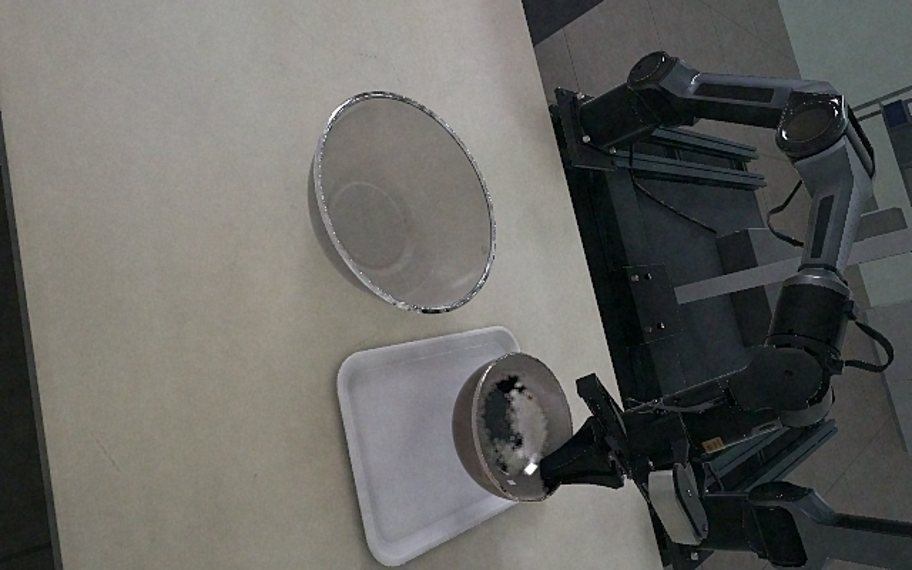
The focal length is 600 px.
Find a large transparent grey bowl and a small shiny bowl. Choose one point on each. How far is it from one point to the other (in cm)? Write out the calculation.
Large transparent grey bowl: at (382, 223), depth ~ 63.9 cm
Small shiny bowl: at (503, 426), depth ~ 60.3 cm
Offset in the image plane ~ 24.2 cm
Depth offset = 63.9 - 60.3 = 3.6 cm
Total distance = sqrt(offset in the image plane**2 + depth offset**2) = sqrt(24.2**2 + 3.6**2) = 24.5 cm
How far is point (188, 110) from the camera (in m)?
0.521
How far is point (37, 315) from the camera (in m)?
0.410
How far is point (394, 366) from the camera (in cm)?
60.2
